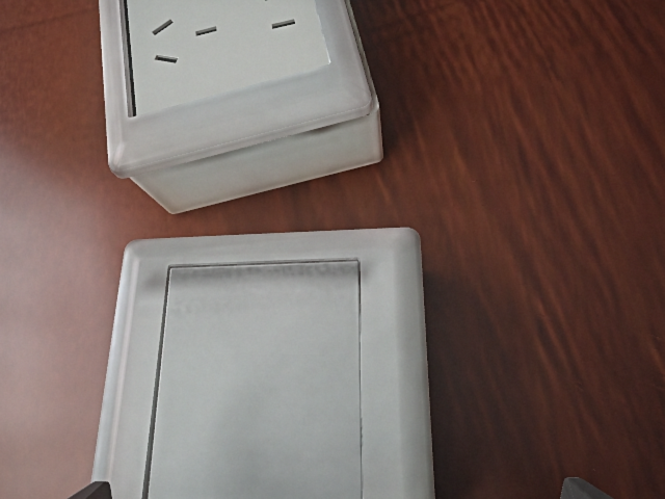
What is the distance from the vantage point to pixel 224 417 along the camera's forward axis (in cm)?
12.9

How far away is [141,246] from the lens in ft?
0.488

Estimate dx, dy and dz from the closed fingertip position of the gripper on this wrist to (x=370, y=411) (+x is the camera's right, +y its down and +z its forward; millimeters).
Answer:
(9, -12, 22)

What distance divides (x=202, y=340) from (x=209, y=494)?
37 mm

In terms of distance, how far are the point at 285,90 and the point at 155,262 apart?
0.065 meters

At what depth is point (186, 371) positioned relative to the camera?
13.4 cm

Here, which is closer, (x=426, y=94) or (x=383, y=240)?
(x=383, y=240)

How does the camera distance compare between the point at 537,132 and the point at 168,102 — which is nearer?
the point at 168,102

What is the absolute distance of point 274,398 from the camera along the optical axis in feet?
0.423

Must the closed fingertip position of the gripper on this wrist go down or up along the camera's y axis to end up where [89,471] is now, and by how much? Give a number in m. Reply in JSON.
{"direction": "down", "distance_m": 0.023}

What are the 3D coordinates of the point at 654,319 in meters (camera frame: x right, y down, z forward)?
(0.102, 0.022, 0.163)

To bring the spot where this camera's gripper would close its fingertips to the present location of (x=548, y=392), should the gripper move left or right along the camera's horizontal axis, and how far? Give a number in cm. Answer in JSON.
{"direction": "right", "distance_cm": 6.7}

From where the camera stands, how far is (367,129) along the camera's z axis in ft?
0.561

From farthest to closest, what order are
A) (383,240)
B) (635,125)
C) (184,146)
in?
(635,125)
(184,146)
(383,240)

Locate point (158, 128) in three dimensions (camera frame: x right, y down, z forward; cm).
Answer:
(-5.5, -3.8, 16.2)

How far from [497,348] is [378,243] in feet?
0.197

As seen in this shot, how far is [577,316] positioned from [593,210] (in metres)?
0.038

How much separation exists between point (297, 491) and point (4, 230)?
16.5 centimetres

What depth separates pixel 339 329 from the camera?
0.132 m

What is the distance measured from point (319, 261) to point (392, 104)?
0.298ft

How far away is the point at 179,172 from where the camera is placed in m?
0.171

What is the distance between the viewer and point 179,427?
0.427 feet

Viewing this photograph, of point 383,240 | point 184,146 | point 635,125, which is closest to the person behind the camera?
point 383,240

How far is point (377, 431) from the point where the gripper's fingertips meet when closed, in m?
0.024

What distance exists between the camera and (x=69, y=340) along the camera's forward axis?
18.8 cm

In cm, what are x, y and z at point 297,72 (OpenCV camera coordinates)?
(-1.1, -5.6, 16.3)

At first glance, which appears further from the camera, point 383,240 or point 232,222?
point 232,222
